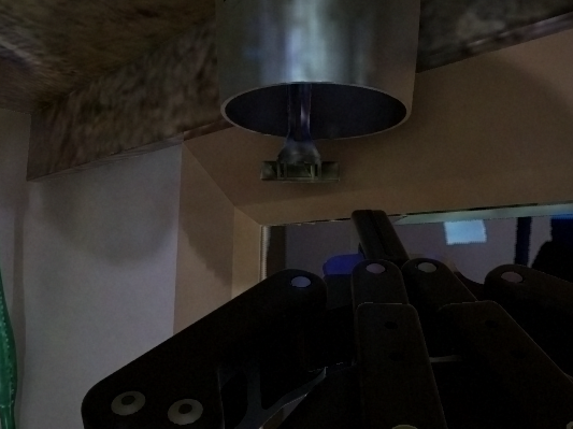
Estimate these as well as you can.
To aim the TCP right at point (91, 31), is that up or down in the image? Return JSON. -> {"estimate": "up"}
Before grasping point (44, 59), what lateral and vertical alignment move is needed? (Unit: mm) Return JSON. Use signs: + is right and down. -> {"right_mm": -217, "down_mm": -20}
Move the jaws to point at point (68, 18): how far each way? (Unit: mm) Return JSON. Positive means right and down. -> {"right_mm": -170, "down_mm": -56}
